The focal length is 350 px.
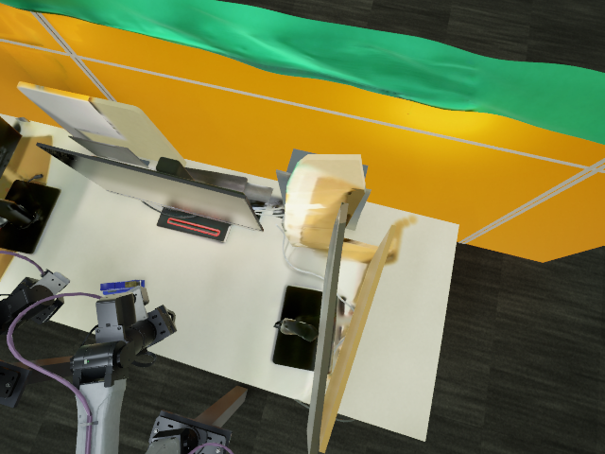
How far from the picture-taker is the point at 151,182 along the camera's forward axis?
816mm

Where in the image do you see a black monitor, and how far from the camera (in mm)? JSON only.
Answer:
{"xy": [302, 312], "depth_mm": 1057}

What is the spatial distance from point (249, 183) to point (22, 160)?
798 millimetres

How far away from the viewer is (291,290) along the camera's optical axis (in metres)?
1.075

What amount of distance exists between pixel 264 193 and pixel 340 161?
55.4 centimetres

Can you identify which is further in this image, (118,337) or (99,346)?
(118,337)

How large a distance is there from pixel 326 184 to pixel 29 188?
106.1 cm

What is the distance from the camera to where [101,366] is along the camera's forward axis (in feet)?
1.912

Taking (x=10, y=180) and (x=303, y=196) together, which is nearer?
(x=303, y=196)

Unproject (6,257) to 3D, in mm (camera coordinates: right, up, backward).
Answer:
(-949, -98, -1131)

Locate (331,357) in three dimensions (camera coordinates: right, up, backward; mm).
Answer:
(83, -378, -1019)

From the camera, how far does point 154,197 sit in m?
0.964

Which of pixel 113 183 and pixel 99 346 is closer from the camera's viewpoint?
pixel 99 346

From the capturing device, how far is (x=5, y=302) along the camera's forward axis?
0.779 meters

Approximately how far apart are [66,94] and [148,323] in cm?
66.4

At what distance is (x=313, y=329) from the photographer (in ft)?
2.950

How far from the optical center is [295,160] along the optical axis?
0.918 meters

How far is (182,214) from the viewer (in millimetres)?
1142
